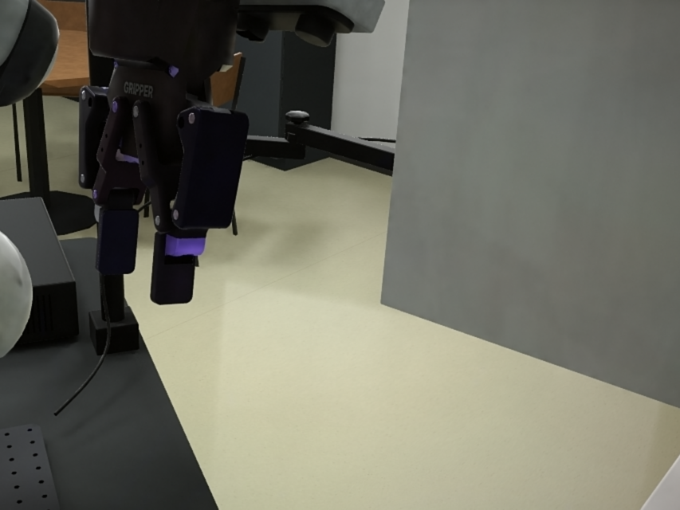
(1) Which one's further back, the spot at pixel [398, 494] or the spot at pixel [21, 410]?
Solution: The spot at pixel [398, 494]
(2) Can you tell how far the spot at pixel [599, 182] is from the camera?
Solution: 14.1 in
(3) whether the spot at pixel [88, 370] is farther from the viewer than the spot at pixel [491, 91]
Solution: Yes
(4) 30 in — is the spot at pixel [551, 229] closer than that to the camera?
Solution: Yes
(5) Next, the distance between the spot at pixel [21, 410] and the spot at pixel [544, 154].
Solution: 35.9 in
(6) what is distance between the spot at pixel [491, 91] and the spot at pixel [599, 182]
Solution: 2.4 in
